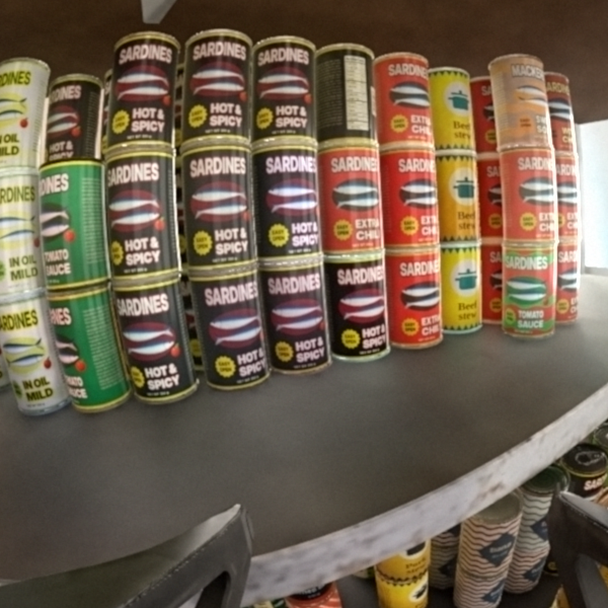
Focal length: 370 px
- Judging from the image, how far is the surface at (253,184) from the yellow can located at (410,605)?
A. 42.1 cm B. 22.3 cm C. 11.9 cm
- A
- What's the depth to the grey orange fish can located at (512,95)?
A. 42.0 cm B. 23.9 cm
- B
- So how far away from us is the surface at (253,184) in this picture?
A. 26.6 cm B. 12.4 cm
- A
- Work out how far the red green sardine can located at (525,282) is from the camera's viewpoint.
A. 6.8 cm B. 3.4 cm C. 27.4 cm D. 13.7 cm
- C
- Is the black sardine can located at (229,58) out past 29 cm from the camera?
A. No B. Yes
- A
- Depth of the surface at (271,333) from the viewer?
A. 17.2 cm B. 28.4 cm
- B
